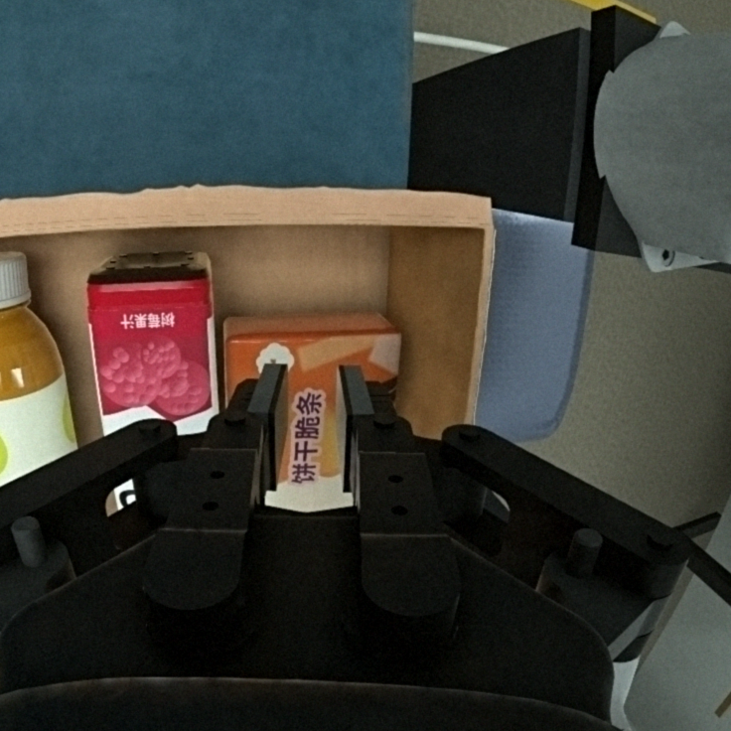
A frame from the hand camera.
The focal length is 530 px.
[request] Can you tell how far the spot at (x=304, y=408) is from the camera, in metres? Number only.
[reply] 0.274
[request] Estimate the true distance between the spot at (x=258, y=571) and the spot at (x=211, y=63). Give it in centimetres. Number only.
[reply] 26.1
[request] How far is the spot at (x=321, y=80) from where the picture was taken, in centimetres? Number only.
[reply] 25.9
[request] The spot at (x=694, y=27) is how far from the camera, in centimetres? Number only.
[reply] 107.7
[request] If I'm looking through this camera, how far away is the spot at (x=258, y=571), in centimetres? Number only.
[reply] 7.1
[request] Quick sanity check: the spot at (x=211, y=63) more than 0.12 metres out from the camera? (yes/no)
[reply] yes
